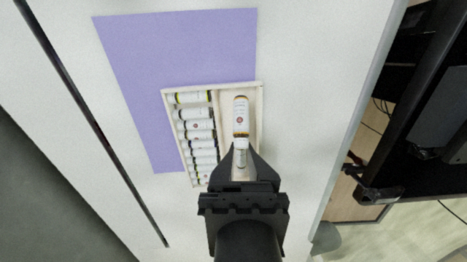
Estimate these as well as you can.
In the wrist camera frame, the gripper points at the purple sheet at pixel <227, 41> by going up.
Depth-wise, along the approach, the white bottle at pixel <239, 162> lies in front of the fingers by eight centimetres.
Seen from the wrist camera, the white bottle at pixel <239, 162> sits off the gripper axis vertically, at ten centimetres down.
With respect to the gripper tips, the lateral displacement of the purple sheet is two centimetres left.
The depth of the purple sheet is twenty-three centimetres.
